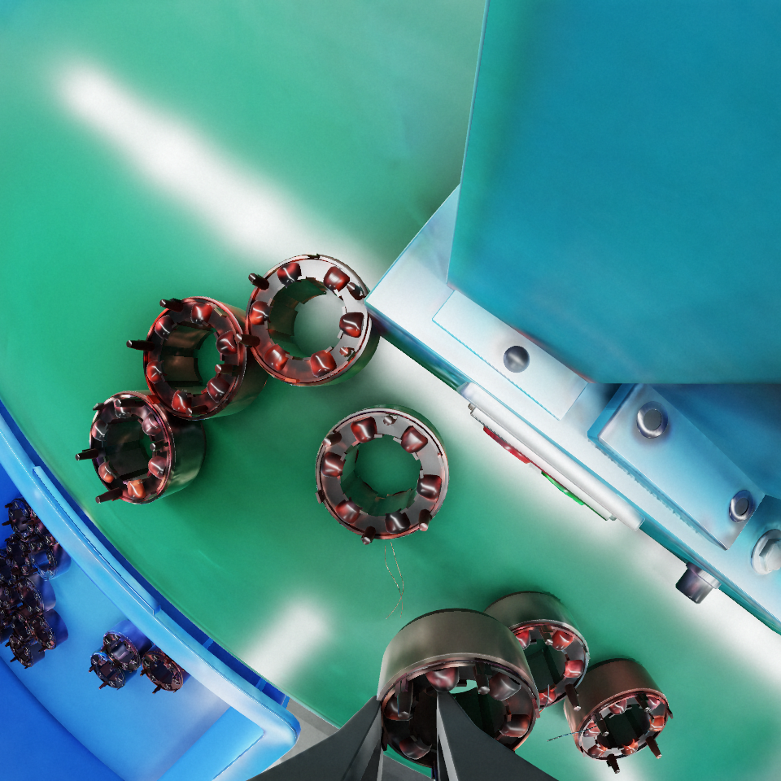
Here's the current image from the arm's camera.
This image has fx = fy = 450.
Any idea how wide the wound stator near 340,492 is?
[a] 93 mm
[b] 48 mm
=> [b]
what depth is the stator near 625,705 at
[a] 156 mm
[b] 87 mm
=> [a]
